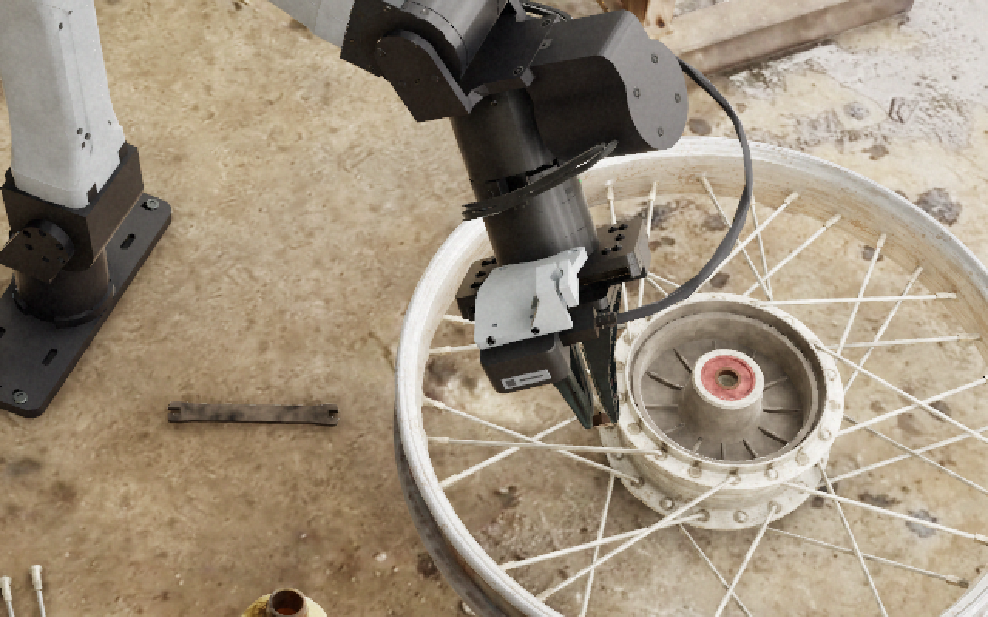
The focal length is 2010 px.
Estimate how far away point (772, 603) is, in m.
1.280
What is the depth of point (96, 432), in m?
1.338
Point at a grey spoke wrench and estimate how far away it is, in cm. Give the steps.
Location: (315, 412)
Opposite edges: (179, 412), (328, 415)
Size in pixels = sqrt((328 - 179)**2 + (415 - 412)**2) = 149 px
Physical size ~ 10.0 cm
Distance = focal length * physical size / size in pixels = 2010 * 10.0 / 149 = 134.9 cm
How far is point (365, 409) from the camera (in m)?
1.363
